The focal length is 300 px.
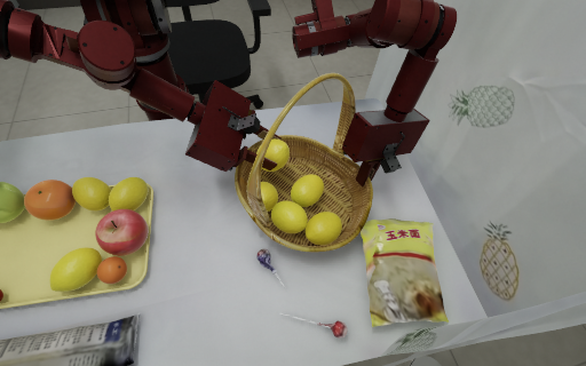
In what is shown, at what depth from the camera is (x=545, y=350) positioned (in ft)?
3.909

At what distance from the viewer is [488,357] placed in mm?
1166

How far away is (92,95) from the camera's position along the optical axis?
1801mm

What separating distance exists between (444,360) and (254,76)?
182.2 cm

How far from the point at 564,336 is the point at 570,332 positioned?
3.7cm

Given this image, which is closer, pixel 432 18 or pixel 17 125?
pixel 432 18

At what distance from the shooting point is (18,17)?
339mm

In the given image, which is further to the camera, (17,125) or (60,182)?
(17,125)

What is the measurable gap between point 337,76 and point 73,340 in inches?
22.19

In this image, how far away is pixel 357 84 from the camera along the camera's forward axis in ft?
6.569

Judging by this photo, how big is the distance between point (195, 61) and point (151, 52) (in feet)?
2.070

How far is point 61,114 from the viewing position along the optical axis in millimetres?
1705

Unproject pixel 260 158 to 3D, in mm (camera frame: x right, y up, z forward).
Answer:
(-44, 33, 406)

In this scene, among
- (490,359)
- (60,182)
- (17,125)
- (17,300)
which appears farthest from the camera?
(17,125)

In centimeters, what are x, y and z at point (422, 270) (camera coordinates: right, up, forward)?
(22.6, -15.2, 52.2)

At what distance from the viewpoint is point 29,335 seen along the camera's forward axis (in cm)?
46.6

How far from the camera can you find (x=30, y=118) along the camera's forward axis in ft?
5.504
